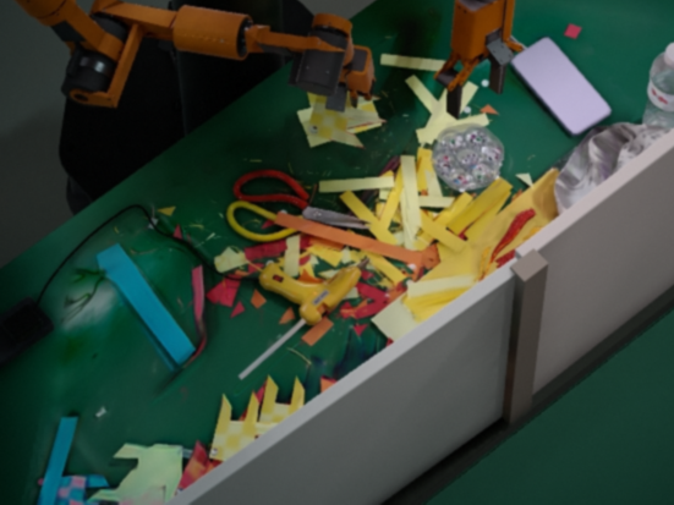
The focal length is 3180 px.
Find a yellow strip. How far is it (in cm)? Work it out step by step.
Pixel: (460, 220)
Edge pixels: (451, 230), (506, 181)
Apparent size = sqrt((506 - 451)^2 + (230 - 181)^2) = 74 px
Real size ≈ 10.8 cm
Depth = focal length * real size / apparent size = 3180 * 10.8 / 74 = 464.1 cm
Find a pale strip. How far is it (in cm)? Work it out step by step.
Pixel: (417, 287)
Edge pixels: (408, 291), (474, 279)
Apparent size = sqrt((474 - 408)^2 + (291 - 279)^2) = 67 px
Real size ≈ 9.3 cm
Depth = focal length * real size / apparent size = 3180 * 9.3 / 67 = 441.4 cm
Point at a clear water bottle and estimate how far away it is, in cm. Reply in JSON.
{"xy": [668, 103], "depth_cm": 438.7}
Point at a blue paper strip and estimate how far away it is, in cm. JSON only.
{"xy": [159, 319], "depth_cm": 437.8}
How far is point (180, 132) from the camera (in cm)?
488.7
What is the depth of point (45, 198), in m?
5.303
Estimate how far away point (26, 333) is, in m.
4.328
